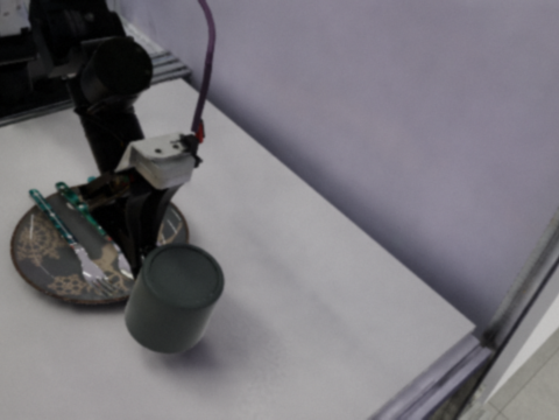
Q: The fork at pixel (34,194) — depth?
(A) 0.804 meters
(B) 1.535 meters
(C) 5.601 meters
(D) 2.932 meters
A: (A)
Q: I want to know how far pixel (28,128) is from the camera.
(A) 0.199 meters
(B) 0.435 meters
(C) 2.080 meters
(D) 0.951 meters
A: (D)
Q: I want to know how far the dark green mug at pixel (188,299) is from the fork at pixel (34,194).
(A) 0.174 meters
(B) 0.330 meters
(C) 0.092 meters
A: (B)
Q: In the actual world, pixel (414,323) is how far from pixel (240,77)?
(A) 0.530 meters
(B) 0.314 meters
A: (A)
